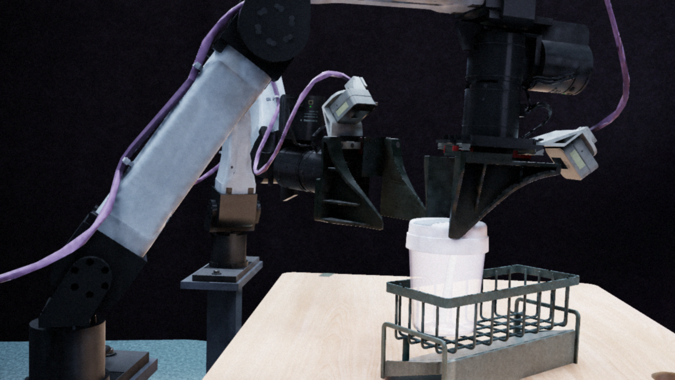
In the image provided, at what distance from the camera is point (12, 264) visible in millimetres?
2180

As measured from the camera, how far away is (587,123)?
1984 millimetres

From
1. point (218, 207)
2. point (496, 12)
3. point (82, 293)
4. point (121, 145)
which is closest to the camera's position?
point (82, 293)

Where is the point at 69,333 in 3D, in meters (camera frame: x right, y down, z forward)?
(-0.224, 0.120, 0.562)

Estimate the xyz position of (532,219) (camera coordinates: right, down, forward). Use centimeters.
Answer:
(58.6, 8.8, 201.5)

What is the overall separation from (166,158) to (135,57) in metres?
1.765

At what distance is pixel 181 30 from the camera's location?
7.304ft

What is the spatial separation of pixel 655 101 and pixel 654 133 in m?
0.095

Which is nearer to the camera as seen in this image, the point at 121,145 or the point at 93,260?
the point at 93,260

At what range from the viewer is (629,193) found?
1.975m

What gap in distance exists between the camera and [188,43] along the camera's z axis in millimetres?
2226

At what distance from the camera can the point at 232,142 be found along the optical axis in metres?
1.129

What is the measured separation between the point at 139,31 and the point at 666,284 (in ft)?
6.015

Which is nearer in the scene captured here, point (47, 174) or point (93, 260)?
point (93, 260)

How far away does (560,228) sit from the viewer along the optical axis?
2009 millimetres

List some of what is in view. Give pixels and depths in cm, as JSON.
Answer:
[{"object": "dark green wire basket", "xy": [501, 360], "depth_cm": 70.5}]

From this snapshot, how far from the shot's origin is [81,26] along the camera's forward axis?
2150mm

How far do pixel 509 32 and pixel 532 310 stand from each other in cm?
53.6
